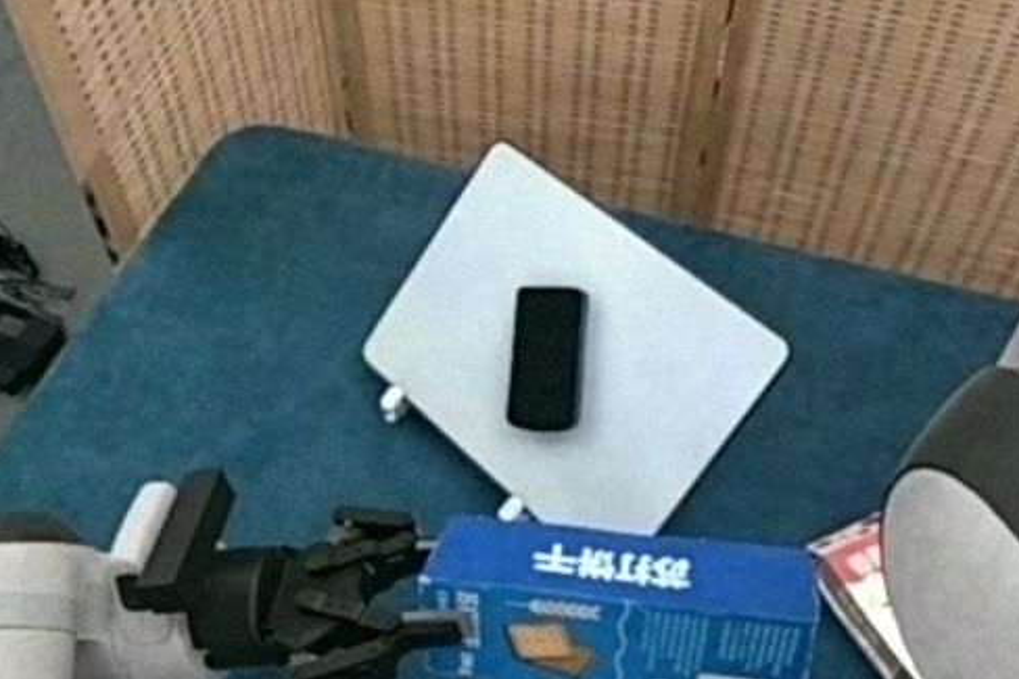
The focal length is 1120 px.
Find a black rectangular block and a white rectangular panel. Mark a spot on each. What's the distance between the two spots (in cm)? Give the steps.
Black rectangular block: at (558, 352), depth: about 84.5 cm
White rectangular panel: at (500, 230), depth: about 90.8 cm
Gap across the image: about 10.4 cm
Depth gap = 90.8 - 84.5 = 6.3 cm
Distance = sqrt(gap across the image^2 + depth gap^2) = sqrt(10.4^2 + 6.3^2) = 12.2 cm
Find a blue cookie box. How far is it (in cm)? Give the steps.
Location: (694, 636)
Edge pixels: (419, 593), (816, 637)
Apparent span = sqrt((816 - 419)^2 + (637 - 593)^2) = 399 px
Actual span: about 21.1 cm
Distance = focal length * actual span / apparent span = 1120 * 21.1 / 399 = 59.2 cm
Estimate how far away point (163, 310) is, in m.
1.053
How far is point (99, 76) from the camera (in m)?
1.046
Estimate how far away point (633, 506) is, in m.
0.821
